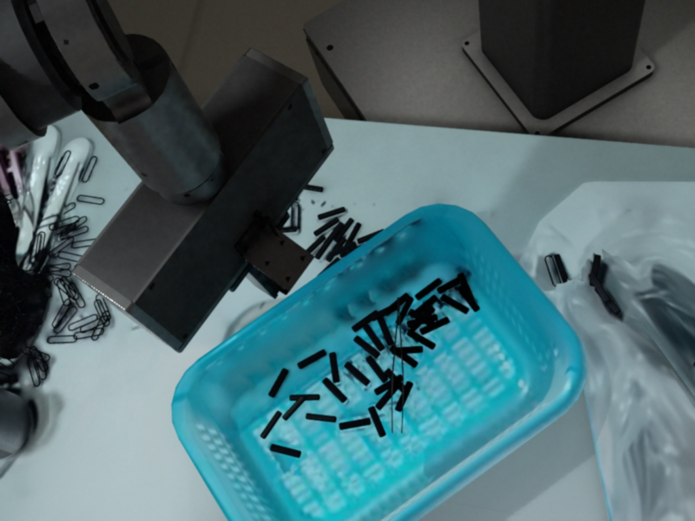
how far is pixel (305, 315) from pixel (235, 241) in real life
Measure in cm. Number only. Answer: 21.5
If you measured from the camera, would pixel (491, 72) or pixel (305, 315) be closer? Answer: pixel (305, 315)
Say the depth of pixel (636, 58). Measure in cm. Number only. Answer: 118.7
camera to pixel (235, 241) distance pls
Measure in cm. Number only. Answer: 53.9
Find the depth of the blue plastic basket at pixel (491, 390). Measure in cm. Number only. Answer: 73.8
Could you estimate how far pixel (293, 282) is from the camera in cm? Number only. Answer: 55.8
